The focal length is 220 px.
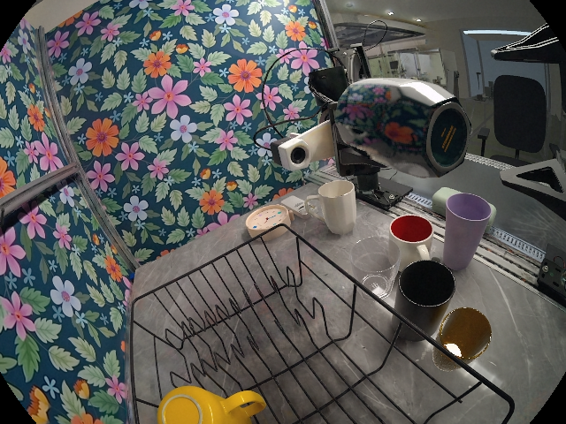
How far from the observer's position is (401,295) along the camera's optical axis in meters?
0.241

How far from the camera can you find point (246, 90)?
0.668 metres

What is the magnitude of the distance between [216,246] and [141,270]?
0.281 metres

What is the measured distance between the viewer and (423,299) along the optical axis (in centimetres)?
30.1

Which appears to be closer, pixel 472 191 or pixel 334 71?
pixel 334 71

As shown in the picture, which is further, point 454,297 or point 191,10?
point 191,10

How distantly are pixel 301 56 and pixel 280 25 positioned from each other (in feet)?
0.488

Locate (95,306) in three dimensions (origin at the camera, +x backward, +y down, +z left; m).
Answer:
(-0.361, 0.222, 0.438)

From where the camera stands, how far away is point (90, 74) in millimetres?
406

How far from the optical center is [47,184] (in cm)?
29.2

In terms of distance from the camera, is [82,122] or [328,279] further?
[82,122]

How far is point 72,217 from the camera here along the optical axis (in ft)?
1.356

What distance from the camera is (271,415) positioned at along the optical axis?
0.721ft

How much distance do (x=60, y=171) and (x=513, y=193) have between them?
1.250m

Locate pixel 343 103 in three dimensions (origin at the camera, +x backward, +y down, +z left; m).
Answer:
(-0.189, -0.102, -0.057)

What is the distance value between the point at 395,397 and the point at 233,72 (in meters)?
0.877

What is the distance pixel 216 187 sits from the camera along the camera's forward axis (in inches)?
29.34
